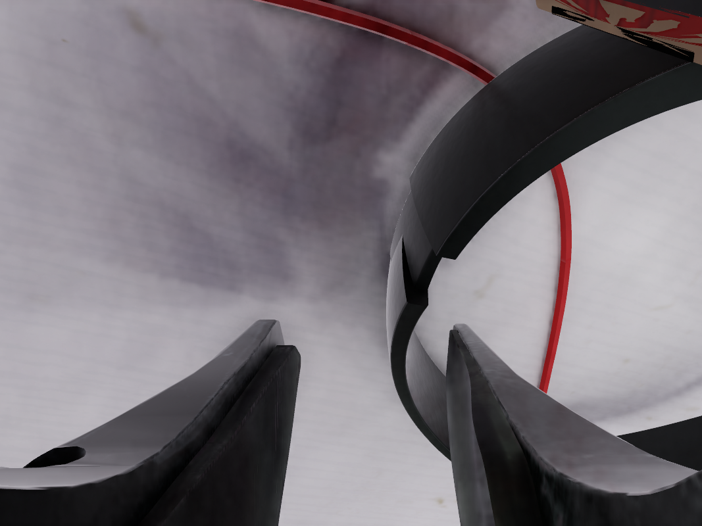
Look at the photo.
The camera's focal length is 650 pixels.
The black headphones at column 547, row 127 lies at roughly 102 millimeters from the camera.
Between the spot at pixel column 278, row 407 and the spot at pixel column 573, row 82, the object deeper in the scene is the spot at pixel column 278, row 407.
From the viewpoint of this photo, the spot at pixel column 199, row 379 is 106 millimeters away.
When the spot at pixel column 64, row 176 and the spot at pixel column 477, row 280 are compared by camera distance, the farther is the spot at pixel column 477, row 280.
